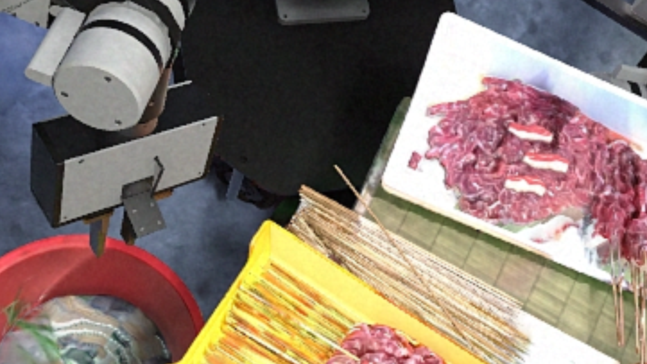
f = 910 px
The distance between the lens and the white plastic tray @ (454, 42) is 1160 millimetres.
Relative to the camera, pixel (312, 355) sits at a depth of 964 millimetres.
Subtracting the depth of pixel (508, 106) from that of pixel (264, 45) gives 461 millimetres.
